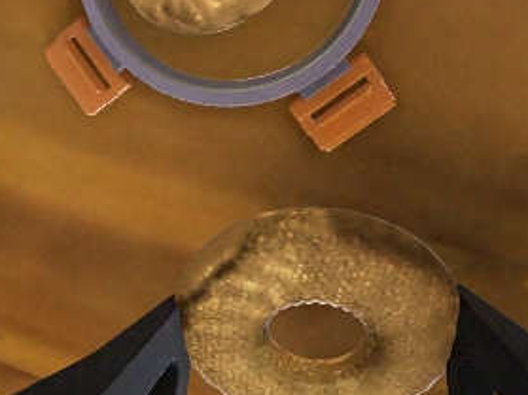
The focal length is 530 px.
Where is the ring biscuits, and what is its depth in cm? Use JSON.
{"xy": [413, 324], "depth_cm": 10.0}
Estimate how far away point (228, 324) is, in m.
0.103
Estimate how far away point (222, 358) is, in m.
0.108
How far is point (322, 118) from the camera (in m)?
0.200
